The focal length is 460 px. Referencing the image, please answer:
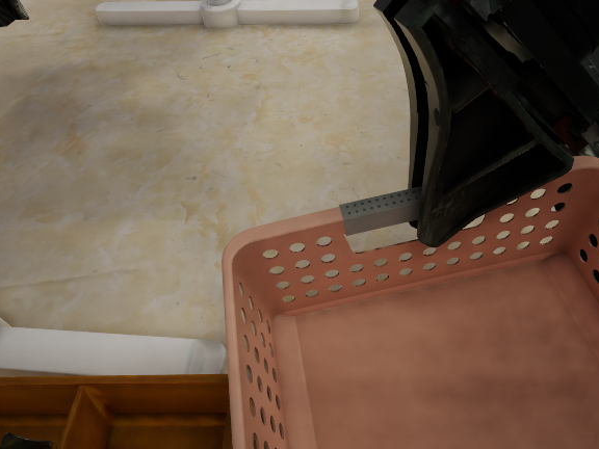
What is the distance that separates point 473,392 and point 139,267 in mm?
258

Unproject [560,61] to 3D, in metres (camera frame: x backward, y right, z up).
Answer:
(-0.170, 0.097, 0.061)

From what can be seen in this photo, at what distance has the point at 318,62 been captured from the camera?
55.1cm

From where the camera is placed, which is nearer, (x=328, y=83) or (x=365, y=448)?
(x=365, y=448)

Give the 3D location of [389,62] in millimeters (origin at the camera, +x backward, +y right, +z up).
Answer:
(-535, 104, 187)

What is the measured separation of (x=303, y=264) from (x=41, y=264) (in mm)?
215

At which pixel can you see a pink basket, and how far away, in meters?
(521, 316), 0.275 meters

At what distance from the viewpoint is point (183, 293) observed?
0.350 meters

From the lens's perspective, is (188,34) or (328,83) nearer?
(328,83)

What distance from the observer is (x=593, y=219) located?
25.4cm

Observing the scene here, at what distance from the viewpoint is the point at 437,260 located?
0.279m

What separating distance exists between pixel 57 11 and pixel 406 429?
30.65 inches

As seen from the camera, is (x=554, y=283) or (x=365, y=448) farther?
(x=554, y=283)

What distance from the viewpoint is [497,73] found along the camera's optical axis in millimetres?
176

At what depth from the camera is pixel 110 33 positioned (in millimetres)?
658

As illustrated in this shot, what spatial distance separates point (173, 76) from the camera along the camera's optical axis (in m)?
0.564

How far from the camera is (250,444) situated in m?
0.185

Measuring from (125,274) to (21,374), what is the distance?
9.5 centimetres
